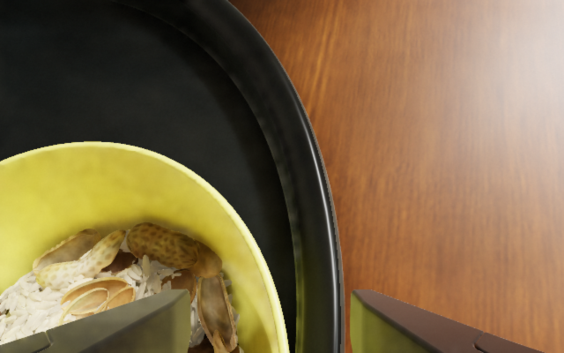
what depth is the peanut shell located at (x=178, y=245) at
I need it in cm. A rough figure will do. 13
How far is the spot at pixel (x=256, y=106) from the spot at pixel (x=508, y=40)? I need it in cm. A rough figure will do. 9
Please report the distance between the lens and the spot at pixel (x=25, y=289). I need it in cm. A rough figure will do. 14
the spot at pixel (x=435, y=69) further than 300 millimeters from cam No.
